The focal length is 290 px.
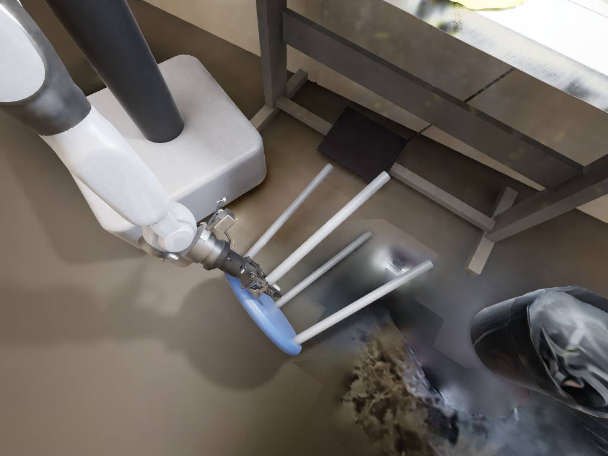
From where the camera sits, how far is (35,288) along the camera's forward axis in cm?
95.2

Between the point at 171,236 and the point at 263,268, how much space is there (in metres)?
0.52

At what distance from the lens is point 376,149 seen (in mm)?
1100

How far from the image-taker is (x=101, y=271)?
98.3 centimetres

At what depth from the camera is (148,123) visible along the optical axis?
2.560 ft

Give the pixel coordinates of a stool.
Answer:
(276, 320)

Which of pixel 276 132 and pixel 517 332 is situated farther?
pixel 276 132

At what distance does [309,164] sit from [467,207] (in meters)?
0.62

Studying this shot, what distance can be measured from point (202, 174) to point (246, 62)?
793mm

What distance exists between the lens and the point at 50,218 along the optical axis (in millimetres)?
1035

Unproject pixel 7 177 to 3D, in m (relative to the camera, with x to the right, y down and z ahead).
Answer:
(-1.106, -0.187, 1.078)

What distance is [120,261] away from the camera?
99.7 cm

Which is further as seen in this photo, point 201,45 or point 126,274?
point 201,45

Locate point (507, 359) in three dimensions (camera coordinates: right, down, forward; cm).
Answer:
(56.5, 36.5, 80.3)

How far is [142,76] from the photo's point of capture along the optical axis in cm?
66.2

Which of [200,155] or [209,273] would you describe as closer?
[200,155]

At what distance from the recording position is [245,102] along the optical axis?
49.54 inches

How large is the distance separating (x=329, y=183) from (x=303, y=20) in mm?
539
